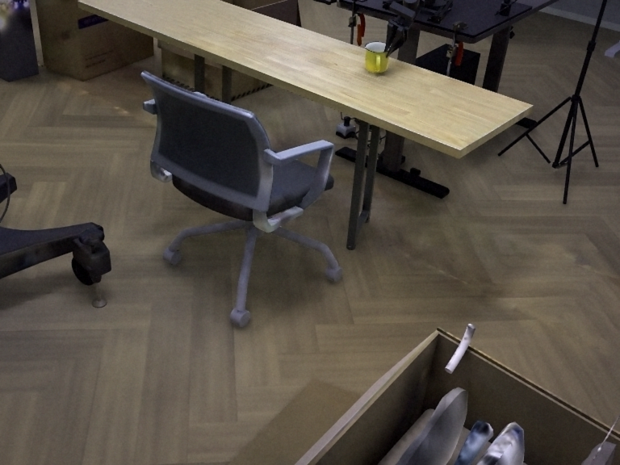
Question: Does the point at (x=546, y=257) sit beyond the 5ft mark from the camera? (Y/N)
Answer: Y.

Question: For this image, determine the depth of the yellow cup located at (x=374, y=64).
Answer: The estimated depth of the yellow cup located at (x=374, y=64) from the camera is 9ft.

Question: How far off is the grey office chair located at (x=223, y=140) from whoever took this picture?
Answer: The photo places the grey office chair located at (x=223, y=140) at a depth of 7ft.

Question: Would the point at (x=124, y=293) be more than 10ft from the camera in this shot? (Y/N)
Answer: N.

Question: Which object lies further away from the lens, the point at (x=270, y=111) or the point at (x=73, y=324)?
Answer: Looking at the point at (x=270, y=111) and the point at (x=73, y=324), the one further back is the point at (x=270, y=111).

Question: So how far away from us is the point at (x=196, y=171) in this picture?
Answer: In camera coordinates, the point at (x=196, y=171) has a depth of 7ft.

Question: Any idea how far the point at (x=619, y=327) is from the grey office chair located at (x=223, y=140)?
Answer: Measured in 3D, the distance from the point at (x=619, y=327) to the grey office chair located at (x=223, y=140) is 5ft.

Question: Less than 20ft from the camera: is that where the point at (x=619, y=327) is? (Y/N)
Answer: Y.

